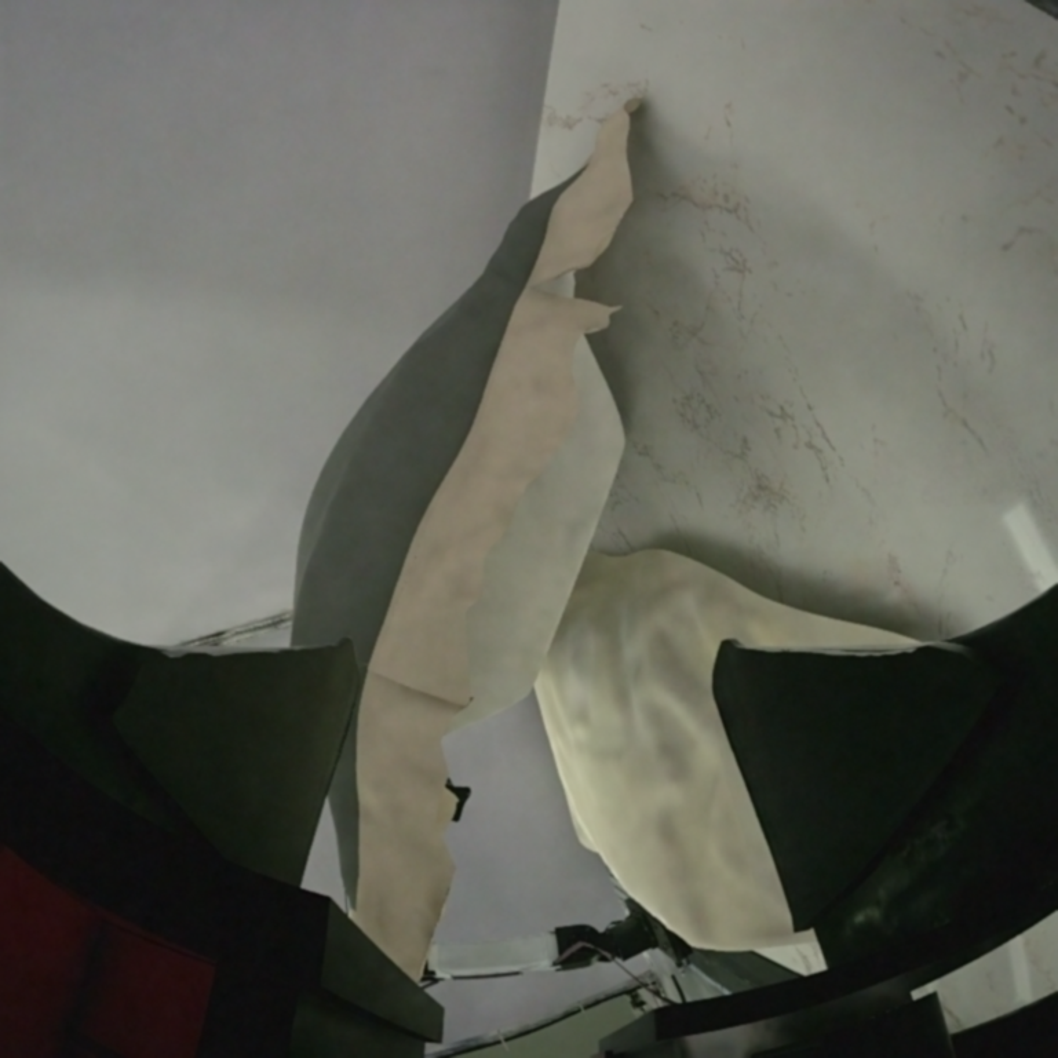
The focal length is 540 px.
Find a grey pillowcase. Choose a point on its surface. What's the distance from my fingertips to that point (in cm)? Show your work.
Where the fingertips would meet: at (534, 640), depth ~ 11.5 cm
Grey pillowcase: at (486, 475), depth ~ 20.3 cm
Forward = object depth - fingertip depth = 20.3 - 11.5 = 8.8 cm
Right of the fingertips ~ -1.7 cm
Down from the fingertips ~ -4.4 cm
Straight-line distance = sqrt(forward**2 + right**2 + down**2) = sqrt(8.8**2 + (-1.7)**2 + (-4.4)**2) = 10.0 cm
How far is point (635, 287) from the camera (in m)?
0.314
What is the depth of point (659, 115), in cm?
22.5
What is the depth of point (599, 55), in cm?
24.1
